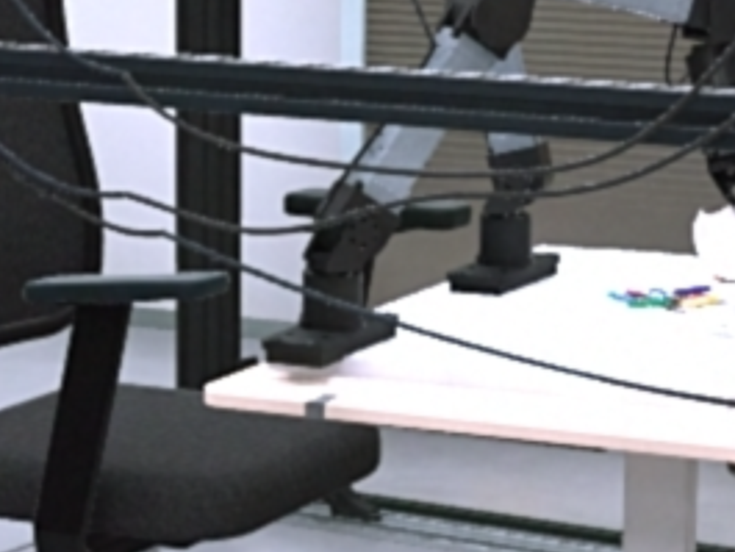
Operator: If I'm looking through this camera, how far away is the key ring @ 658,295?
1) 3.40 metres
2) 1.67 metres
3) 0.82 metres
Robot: 1
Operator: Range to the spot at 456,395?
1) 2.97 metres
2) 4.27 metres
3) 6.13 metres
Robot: 1
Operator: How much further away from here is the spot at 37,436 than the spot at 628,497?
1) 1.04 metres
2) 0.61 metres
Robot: 2
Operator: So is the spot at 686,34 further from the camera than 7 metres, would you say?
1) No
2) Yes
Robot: 1
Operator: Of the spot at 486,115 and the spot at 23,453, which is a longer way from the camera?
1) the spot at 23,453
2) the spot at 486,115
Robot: 1
